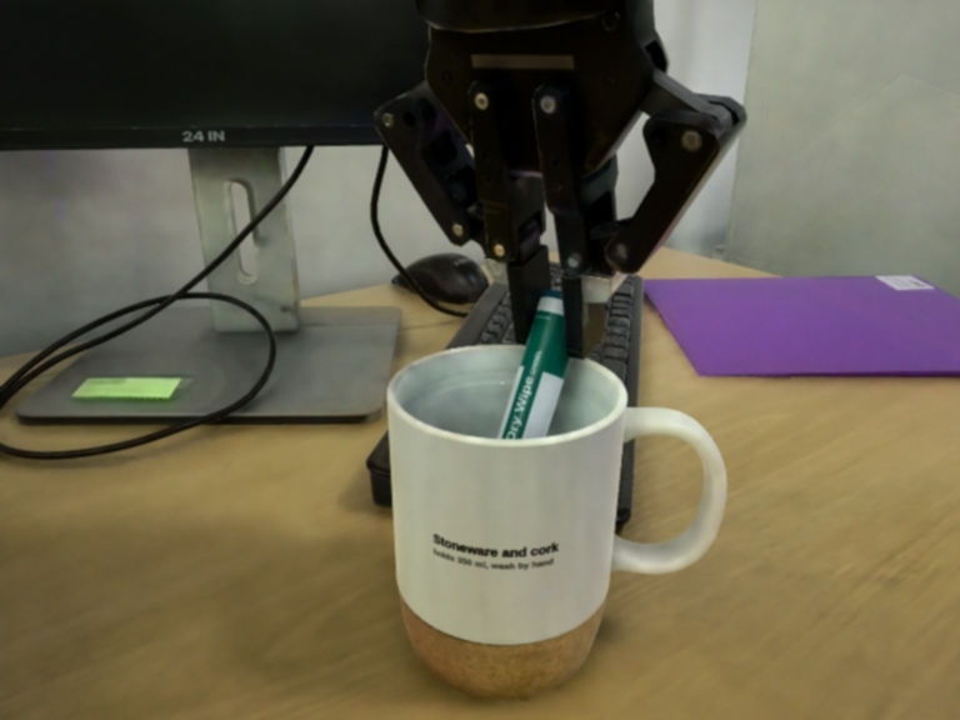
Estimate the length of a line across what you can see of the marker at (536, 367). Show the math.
True span ~ 1.8 cm
Edge pixels: (520, 362), (564, 376)
Apparent span = sqrt((564 - 520)**2 + (376 - 362)**2) = 46 px
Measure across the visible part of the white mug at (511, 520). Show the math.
True span ~ 12.5 cm
Edge pixels: (393, 527), (723, 510)
Apparent span = sqrt((723 - 393)**2 + (527 - 510)**2) = 330 px
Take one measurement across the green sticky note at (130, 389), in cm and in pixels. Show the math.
True span ~ 6.6 cm
Edge pixels: (76, 390), (174, 389)
Apparent span = sqrt((174 - 76)**2 + (390 - 389)**2) = 98 px
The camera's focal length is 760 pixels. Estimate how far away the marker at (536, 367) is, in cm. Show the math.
Distance from the camera = focal length * true span / apparent span = 760 * 1.8 / 46 = 29.7 cm
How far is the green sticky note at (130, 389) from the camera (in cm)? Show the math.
Distance from the camera = focal length * true span / apparent span = 760 * 6.6 / 98 = 51.2 cm
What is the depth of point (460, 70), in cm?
25.6
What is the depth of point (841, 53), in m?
0.886
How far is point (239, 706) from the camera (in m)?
0.285
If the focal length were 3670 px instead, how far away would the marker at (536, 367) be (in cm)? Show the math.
Distance from the camera = focal length * true span / apparent span = 3670 * 1.8 / 46 = 143.6 cm
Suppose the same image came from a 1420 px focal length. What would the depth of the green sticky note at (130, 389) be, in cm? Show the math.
Distance from the camera = focal length * true span / apparent span = 1420 * 6.6 / 98 = 95.6 cm
